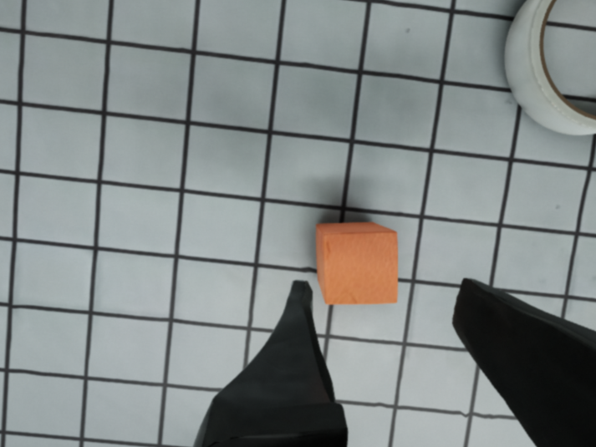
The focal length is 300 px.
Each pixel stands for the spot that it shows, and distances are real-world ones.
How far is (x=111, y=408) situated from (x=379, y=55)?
0.261 metres

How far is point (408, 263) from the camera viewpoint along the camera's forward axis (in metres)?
0.184

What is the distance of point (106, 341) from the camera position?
0.179m

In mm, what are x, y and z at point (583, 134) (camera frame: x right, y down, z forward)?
(159, -52, 172)

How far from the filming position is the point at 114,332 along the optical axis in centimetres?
17.9

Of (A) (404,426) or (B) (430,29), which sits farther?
(A) (404,426)

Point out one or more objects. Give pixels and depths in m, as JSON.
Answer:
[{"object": "orange block", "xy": [351, 277], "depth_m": 0.146}]

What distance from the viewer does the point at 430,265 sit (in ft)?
0.608

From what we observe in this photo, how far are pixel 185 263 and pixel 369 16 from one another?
0.175m

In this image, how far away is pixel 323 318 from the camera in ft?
0.611

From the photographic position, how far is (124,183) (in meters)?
0.164

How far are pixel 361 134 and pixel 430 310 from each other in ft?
0.372

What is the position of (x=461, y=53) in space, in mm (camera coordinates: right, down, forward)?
(92, -98, 164)

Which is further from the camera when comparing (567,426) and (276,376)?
(567,426)

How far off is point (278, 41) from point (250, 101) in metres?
0.037

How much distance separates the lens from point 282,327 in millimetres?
81

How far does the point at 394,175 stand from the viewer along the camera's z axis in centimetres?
17.4

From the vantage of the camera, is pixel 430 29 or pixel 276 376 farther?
pixel 430 29
